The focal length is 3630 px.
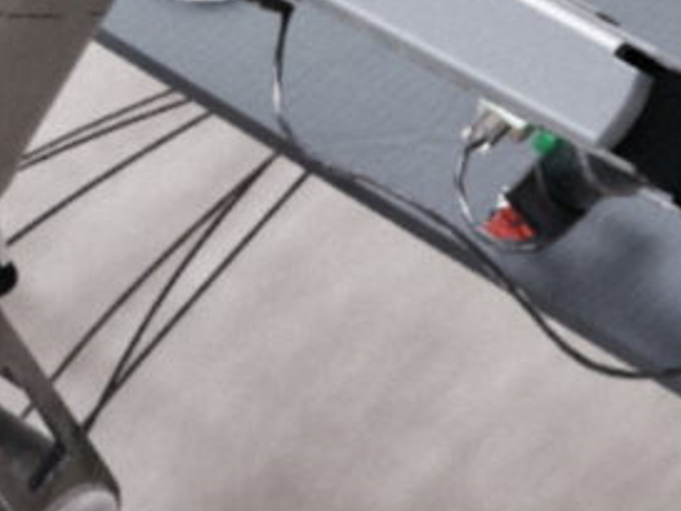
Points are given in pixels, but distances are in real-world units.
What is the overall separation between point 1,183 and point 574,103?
1.712 feet

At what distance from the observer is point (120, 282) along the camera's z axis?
3942 mm

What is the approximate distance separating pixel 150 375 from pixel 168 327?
59 millimetres

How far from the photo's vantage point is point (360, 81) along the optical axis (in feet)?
9.44

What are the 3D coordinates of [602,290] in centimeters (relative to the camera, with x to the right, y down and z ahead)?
(19.6, 2.6, 271.4)

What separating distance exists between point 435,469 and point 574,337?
0.700 ft

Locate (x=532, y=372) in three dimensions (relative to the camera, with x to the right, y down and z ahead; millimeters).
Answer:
(200, 122, 3784)

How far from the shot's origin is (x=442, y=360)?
12.507 feet

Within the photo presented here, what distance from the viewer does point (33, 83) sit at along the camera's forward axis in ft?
8.29

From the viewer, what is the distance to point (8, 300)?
395.2cm

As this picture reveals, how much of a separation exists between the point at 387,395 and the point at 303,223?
25.6 centimetres

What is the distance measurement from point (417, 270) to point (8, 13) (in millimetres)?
1486

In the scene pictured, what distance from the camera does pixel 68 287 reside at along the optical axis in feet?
12.96

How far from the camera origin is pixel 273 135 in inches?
112.79

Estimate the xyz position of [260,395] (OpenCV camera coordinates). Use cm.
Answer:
(-8.4, 14.7, 382.2)

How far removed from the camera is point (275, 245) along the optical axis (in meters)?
3.94

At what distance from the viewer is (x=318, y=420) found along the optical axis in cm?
379.0
